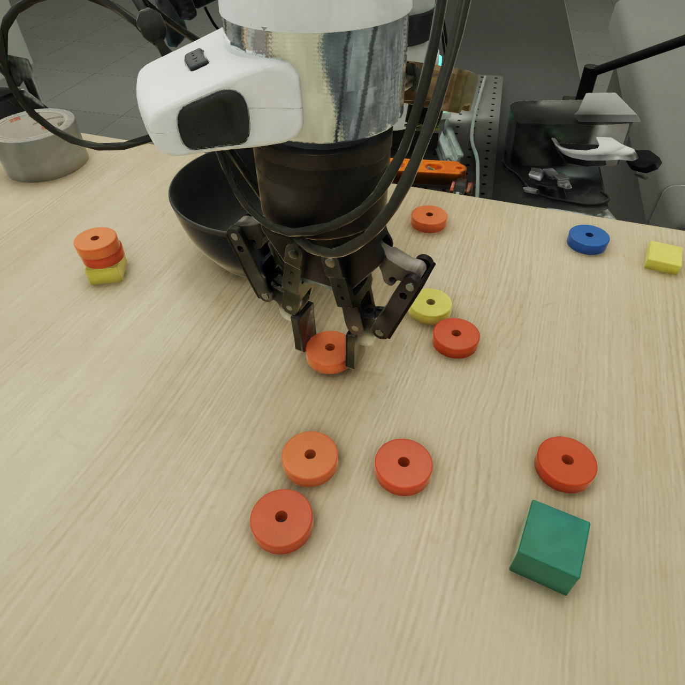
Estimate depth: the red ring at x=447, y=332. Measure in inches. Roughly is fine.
17 in
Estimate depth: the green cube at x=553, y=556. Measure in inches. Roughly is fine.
11 in
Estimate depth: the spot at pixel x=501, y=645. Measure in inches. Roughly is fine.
11 in
